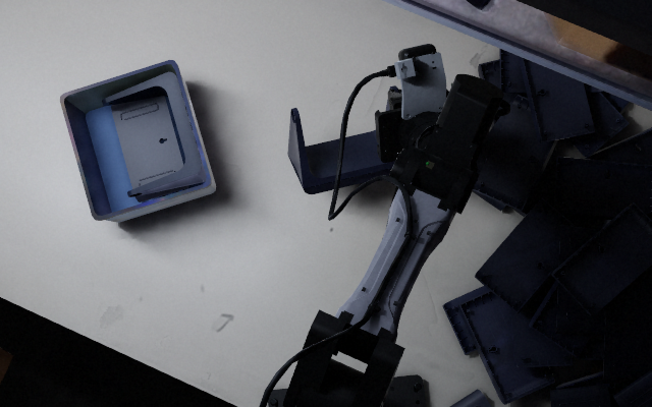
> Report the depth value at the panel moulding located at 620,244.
roughly 1.62 m
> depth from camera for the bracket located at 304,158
roughly 1.60 m
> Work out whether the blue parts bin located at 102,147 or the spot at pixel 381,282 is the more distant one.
the blue parts bin located at 102,147
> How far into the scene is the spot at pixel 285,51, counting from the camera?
roughly 1.76 m
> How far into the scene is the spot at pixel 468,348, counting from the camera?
roughly 1.68 m
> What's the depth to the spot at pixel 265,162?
roughly 1.74 m
